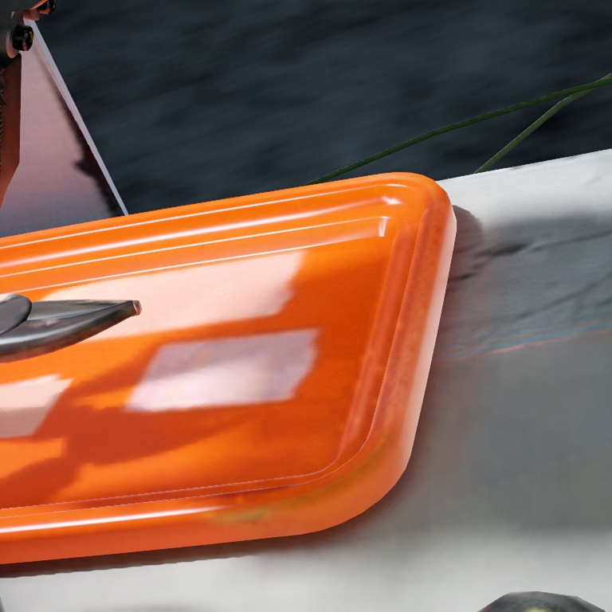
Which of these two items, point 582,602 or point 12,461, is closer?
point 582,602

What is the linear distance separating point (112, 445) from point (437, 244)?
8.6 centimetres

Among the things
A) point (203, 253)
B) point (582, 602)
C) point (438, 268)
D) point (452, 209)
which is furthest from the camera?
point (203, 253)

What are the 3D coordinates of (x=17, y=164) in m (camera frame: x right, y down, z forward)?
(-0.065, -0.032, 0.332)

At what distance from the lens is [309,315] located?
0.345 meters

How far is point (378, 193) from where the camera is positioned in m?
0.367

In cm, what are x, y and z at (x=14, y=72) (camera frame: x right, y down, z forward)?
(-6.2, -5.0, 31.8)

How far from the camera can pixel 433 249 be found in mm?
335

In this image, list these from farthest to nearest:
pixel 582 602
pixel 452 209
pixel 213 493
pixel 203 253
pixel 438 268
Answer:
pixel 203 253 > pixel 452 209 > pixel 438 268 > pixel 213 493 > pixel 582 602

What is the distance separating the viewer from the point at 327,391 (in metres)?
0.320

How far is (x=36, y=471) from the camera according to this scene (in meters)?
0.330

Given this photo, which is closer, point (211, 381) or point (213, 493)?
point (213, 493)

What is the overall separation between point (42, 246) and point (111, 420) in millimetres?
81

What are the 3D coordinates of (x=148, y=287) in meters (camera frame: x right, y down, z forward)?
(-0.040, -0.005, 0.379)

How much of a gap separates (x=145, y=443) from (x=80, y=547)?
3.4 cm

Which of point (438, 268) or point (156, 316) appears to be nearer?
point (438, 268)

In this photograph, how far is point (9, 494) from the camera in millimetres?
326

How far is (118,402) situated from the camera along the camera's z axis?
0.342 meters

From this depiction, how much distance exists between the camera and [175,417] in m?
0.330

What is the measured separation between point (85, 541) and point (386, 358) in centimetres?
7.3

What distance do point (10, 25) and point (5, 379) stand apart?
96 mm

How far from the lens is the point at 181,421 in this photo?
0.328 m
